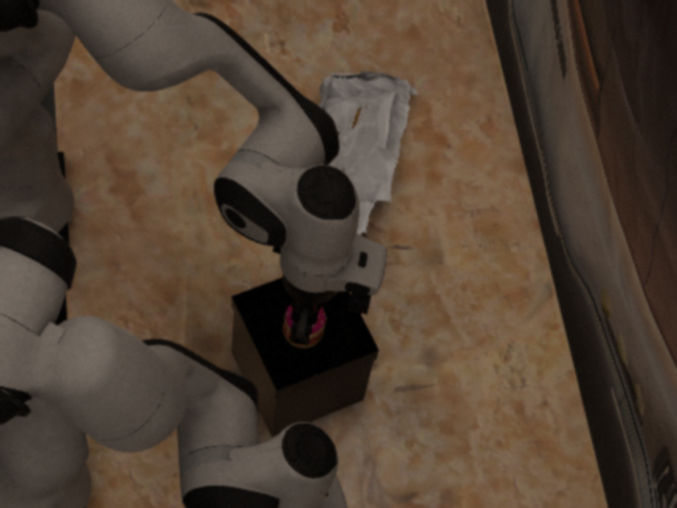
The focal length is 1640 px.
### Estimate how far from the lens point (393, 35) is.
2.66 m

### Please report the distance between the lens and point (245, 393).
1.93 m

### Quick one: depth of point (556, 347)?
2.42 m

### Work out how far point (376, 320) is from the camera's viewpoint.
2.42 m

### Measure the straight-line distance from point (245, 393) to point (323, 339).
0.32 m

